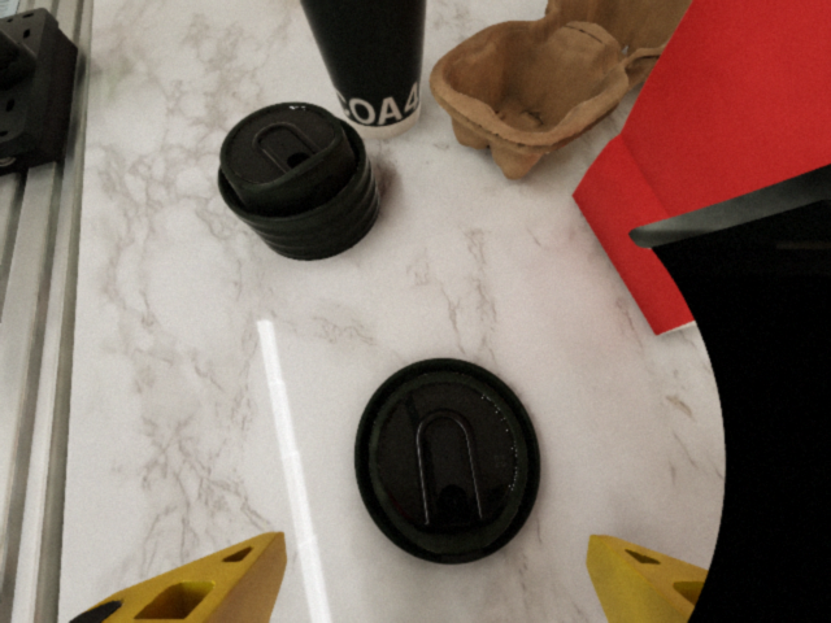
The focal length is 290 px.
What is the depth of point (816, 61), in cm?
8.1
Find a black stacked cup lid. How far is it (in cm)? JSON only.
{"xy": [316, 255], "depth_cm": 18.6}
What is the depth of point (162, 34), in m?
0.305
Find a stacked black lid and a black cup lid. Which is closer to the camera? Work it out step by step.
Stacked black lid: pixel (316, 147), depth ~ 15.8 cm
Black cup lid: pixel (440, 460), depth ~ 12.6 cm
Depths: 12.6 < 15.8
Closer to the camera: black cup lid
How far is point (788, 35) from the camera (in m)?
0.084
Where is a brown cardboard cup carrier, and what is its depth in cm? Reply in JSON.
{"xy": [503, 153], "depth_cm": 18.5}
